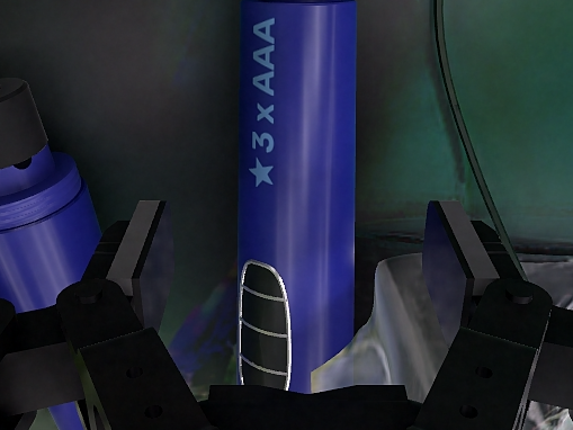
How much distance separates the camera from the large blue tube at (281, 315)?
Options: 33.1 cm | 20.4 cm
20.4 cm

What is the direct line distance between the large blue tube at (281, 315) and pixel (89, 334)?
Options: 5.8 cm | 9.3 cm | 14.8 cm | 3.7 cm
9.3 cm

Say how far pixel (325, 124) is from pixel (313, 180).
Options: 3.4 cm | 1.6 cm | 7.0 cm
1.6 cm

Camera-to-pixel (473, 247) range?
Options: 41.6 cm | 20.6 cm | 14.5 cm | 29.3 cm
14.5 cm

For this image, determine the depth of pixel (133, 281).
Options: 13.4 cm | 22.1 cm | 8.2 cm | 5.0 cm
13.4 cm

What distance is pixel (244, 204) from the camera at?
Options: 20.1 cm | 40.7 cm | 9.9 cm | 82.5 cm
20.1 cm

